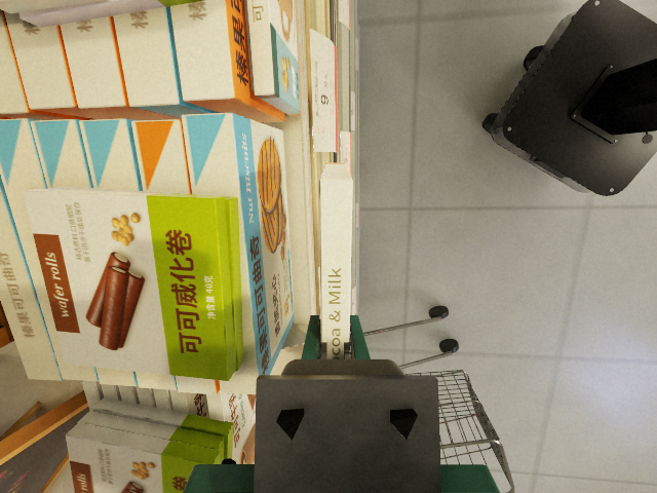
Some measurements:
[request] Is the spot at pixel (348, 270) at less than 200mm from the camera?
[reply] yes
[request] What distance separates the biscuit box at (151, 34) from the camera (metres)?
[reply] 0.144m
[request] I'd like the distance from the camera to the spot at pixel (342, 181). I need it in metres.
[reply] 0.104m
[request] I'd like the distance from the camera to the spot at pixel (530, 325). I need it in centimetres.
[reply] 159.6cm
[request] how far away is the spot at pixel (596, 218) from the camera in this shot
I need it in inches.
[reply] 55.9in
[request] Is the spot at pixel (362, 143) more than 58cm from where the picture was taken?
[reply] yes
